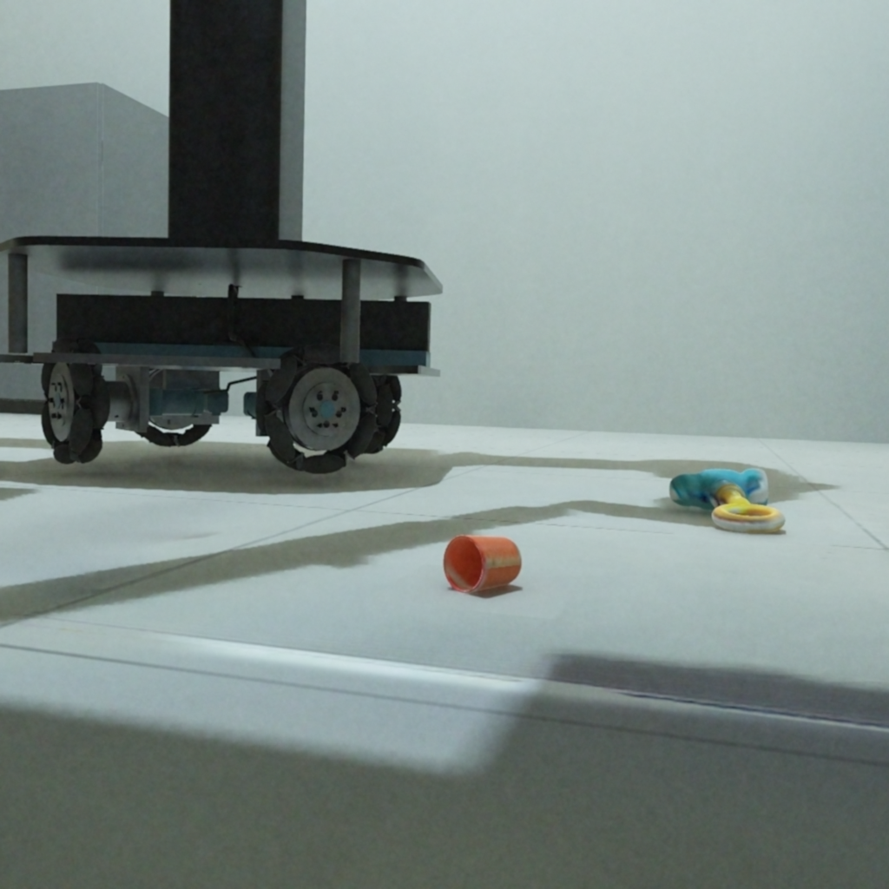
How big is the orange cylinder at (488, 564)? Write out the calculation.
True size ≈ 4.6 cm
Edge pixels: (442, 564), (521, 564)
Size in the image = 521 - 442 = 79 px
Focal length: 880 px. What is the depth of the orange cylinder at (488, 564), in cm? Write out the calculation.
Depth = focal length * true size / size in the image = 880 * 4.6 / 79 = 51.2 cm
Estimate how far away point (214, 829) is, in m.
0.231
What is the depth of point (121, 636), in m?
0.399
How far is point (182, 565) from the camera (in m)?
0.555
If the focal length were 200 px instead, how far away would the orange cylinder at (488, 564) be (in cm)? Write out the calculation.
Depth = focal length * true size / size in the image = 200 * 4.6 / 79 = 11.6 cm
